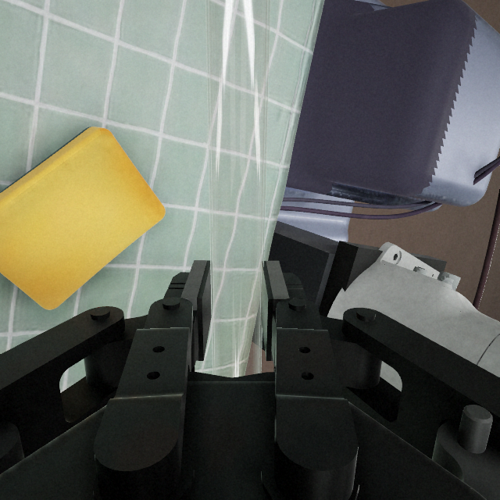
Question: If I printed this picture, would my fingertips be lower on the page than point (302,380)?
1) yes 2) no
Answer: 2

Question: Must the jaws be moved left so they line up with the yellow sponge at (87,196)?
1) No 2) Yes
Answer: 2

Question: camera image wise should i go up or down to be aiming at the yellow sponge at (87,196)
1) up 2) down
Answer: 1

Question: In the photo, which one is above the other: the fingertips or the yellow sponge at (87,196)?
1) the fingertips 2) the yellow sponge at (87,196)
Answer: 2

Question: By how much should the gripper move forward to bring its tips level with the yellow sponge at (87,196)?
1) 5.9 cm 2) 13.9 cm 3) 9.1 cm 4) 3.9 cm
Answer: 3

